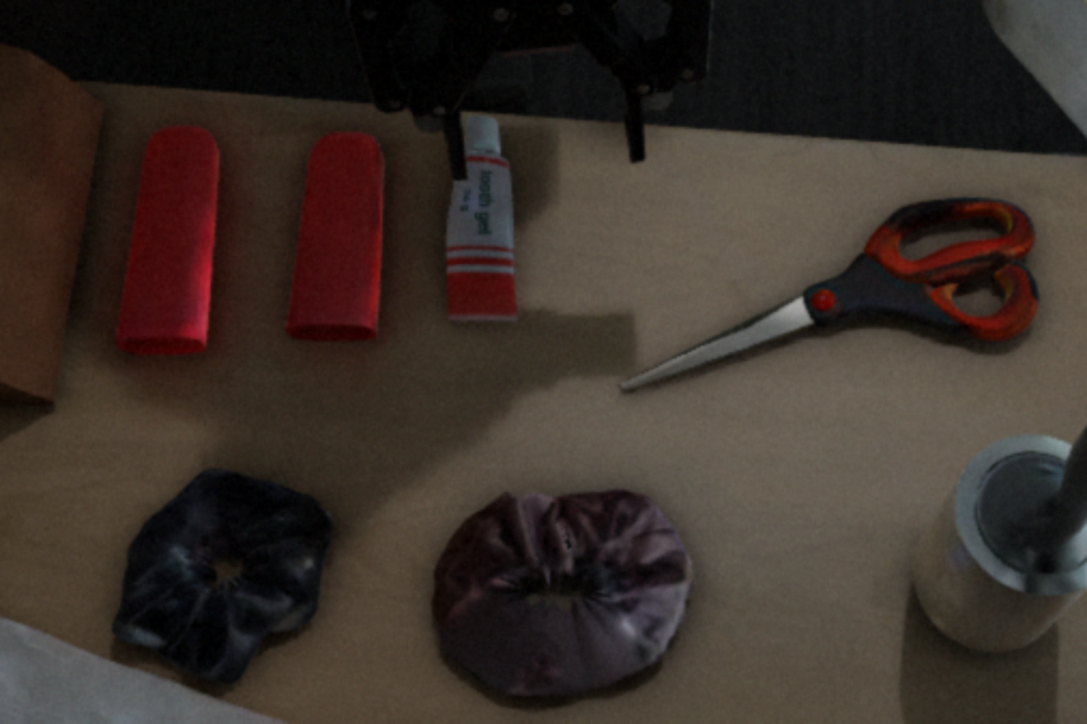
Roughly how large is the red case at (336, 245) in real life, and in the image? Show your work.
True size ≈ 10.5 cm
Edge pixels: (331, 341), (342, 131)
Size in the image = sqrt((342 - 331)^2 + (341 - 131)^2) = 210 px
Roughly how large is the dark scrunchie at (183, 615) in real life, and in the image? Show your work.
True size ≈ 9.2 cm
Edge pixels: (197, 676), (249, 477)
Size in the image = sqrt((249 - 197)^2 + (676 - 477)^2) = 206 px
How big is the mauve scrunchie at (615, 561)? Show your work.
True size ≈ 11.4 cm
Edge pixels: (431, 596), (691, 590)
Size in the image = sqrt((691 - 431)^2 + (596 - 590)^2) = 260 px
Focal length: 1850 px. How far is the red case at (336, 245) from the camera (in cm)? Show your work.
Distance from the camera = focal length * true size / size in the image = 1850 * 10.5 / 210 = 92.5 cm
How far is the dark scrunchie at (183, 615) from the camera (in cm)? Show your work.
Distance from the camera = focal length * true size / size in the image = 1850 * 9.2 / 206 = 82.6 cm
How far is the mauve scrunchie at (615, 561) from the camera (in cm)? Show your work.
Distance from the camera = focal length * true size / size in the image = 1850 * 11.4 / 260 = 81.1 cm
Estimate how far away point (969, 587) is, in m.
0.750
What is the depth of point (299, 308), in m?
0.866
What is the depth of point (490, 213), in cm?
88.7
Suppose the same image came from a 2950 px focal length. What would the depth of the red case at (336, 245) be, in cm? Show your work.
Distance from the camera = focal length * true size / size in the image = 2950 * 10.5 / 210 = 147.5 cm
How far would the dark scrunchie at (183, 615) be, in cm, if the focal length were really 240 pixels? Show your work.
Distance from the camera = focal length * true size / size in the image = 240 * 9.2 / 206 = 10.7 cm
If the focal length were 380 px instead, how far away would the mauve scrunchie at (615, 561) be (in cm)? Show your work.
Distance from the camera = focal length * true size / size in the image = 380 * 11.4 / 260 = 16.7 cm
